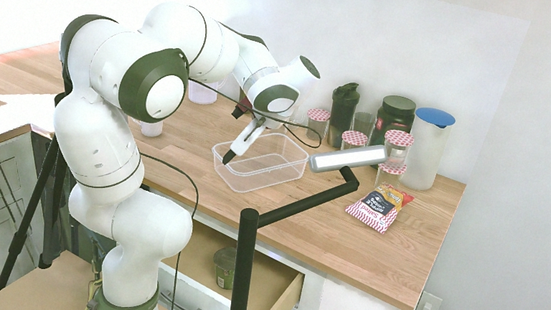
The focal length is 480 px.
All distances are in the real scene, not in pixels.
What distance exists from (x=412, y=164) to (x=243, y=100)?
24.79 inches

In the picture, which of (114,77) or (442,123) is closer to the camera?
(114,77)

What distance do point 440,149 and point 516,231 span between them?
41.3 cm

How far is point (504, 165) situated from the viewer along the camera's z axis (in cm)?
151.0

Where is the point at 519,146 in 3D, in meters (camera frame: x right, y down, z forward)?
(0.753, -0.025, 1.465)

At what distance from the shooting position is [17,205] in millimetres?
1680

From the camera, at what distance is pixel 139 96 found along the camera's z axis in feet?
2.11

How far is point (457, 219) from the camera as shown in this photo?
1.67m

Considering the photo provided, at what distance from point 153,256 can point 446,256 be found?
122.5cm

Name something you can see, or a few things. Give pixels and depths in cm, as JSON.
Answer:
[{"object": "chip bag", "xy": [371, 206], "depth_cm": 136.2}]

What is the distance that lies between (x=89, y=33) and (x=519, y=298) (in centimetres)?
163.5

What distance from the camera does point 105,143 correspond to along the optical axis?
707mm

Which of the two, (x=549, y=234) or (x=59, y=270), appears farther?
(x=549, y=234)

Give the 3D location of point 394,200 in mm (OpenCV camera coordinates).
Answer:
(342, 131, 1369)

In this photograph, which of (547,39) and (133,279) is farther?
(547,39)

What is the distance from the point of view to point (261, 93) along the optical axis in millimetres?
1003

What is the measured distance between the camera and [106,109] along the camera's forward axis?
0.70 m

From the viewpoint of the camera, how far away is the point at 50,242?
1199 mm
